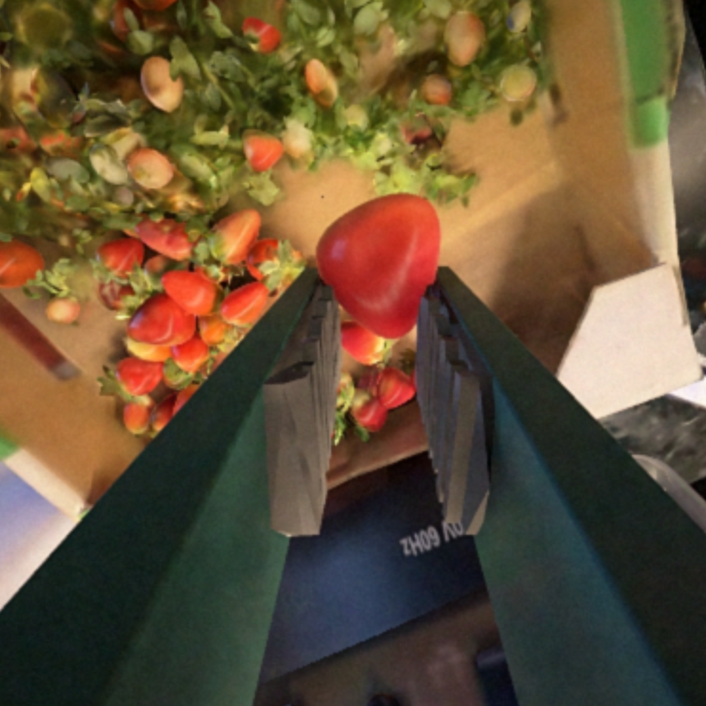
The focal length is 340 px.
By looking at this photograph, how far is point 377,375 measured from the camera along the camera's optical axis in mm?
227

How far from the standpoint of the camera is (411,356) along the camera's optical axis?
0.224 metres

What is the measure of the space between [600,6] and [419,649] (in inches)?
11.07

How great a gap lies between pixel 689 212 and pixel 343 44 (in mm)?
227

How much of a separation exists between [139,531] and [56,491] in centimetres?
24.4

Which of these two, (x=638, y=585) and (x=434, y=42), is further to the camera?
(x=434, y=42)

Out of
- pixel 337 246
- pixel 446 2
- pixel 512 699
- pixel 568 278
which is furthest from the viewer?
pixel 568 278

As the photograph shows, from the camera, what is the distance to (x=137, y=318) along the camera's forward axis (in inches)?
7.48

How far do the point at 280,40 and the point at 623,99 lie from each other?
0.140m

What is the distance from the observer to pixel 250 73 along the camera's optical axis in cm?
13.9

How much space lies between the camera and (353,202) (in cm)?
18.0

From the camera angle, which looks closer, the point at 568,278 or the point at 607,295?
the point at 607,295

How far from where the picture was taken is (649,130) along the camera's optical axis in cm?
10.2

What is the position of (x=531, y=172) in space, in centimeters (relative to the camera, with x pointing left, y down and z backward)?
(-10.0, -10.3, -16.7)

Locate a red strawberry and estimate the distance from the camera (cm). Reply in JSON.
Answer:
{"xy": [383, 254], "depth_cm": 5.6}

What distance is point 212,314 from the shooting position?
20.5 cm

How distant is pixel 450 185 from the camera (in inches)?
6.47

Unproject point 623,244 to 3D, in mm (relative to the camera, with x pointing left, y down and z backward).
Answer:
(-128, -53, -143)
